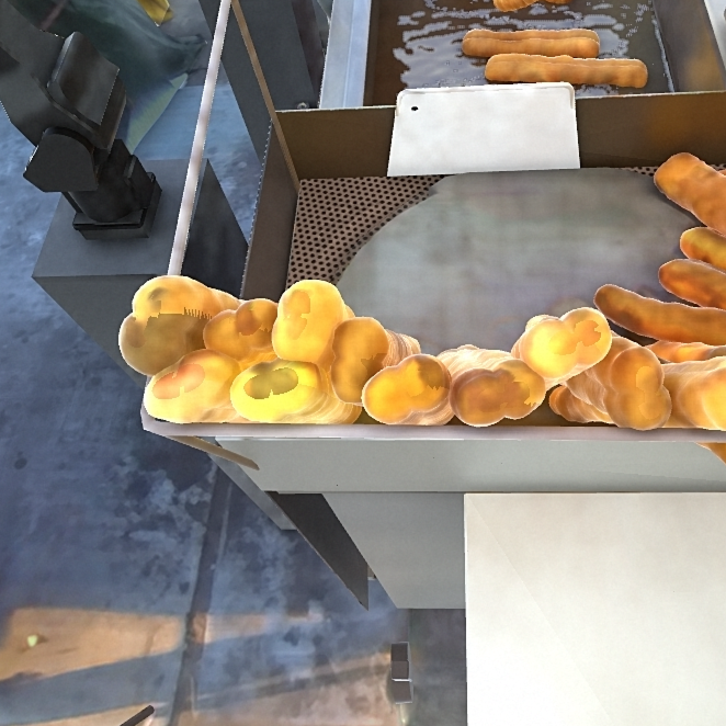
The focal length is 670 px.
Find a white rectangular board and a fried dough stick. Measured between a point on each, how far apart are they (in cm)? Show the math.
White rectangular board: pixel (544, 115), depth ≈ 57.1 cm
Fried dough stick: pixel (585, 338), depth ≈ 28.0 cm
Gap across the image ≈ 19.7 cm
Depth gap = 57.1 − 28.0 = 29.1 cm
Total distance = √(gap across the image² + depth gap²) = √(19.7² + 29.1²) = 35.1 cm
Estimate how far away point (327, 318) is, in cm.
29.8
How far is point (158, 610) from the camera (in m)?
1.35
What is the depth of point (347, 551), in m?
0.87
